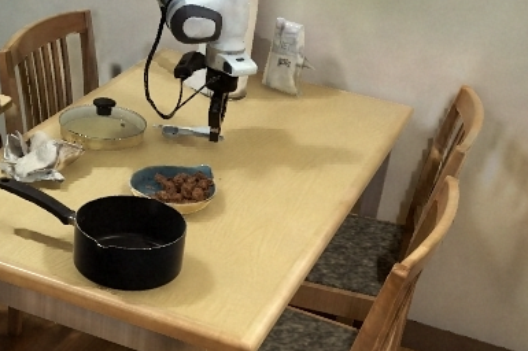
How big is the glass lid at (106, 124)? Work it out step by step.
Actual size ≈ 20.5 cm
Endpoints: (59, 124), (146, 124)
Apparent size = 146 - 59 = 87 px
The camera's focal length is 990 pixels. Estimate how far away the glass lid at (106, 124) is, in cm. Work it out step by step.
Depth = focal length × actual size / apparent size = 990 × 20.5 / 87 = 233.3 cm
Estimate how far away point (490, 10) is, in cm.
253.2
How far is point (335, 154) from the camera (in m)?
2.359
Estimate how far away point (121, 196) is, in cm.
186.4
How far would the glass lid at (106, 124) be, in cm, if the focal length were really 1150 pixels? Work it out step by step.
Depth = focal length × actual size / apparent size = 1150 × 20.5 / 87 = 271.0 cm
